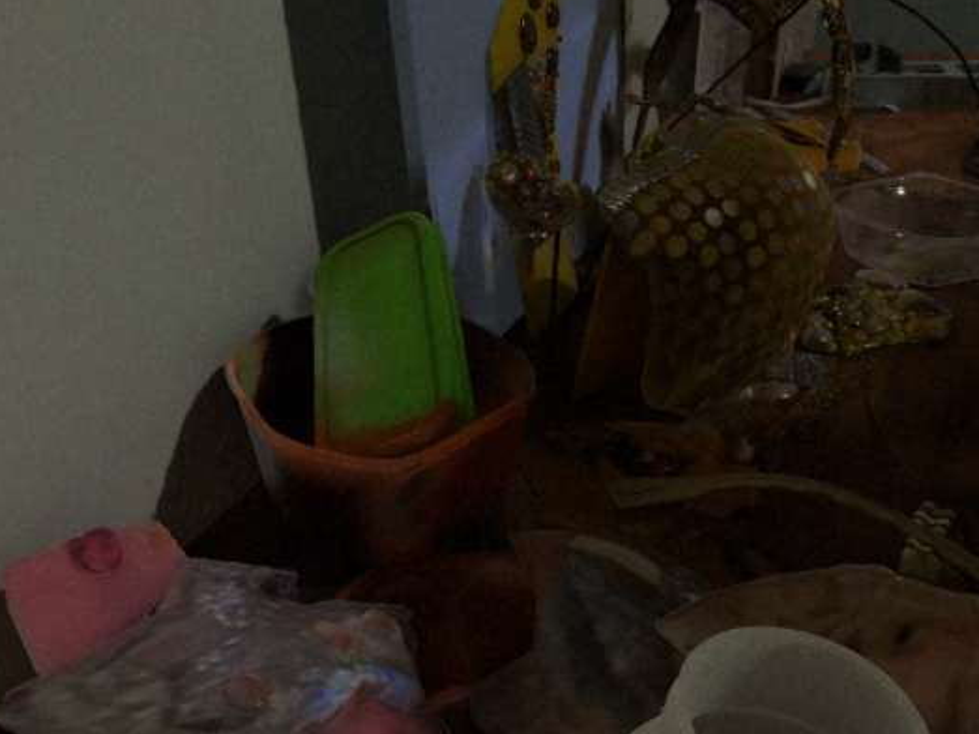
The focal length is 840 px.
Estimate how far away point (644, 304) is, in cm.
48.7
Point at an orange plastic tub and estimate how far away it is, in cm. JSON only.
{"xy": [440, 512], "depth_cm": 35.7}
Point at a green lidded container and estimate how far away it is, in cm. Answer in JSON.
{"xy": [412, 369], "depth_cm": 35.7}
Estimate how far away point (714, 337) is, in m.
0.44
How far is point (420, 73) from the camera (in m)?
0.43
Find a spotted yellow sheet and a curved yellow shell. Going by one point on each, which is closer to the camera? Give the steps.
Spotted yellow sheet: pixel (530, 96), depth ≈ 51.5 cm
Curved yellow shell: pixel (755, 251), depth ≈ 43.2 cm
Compare the depths: 43.2 < 51.5
Answer: curved yellow shell
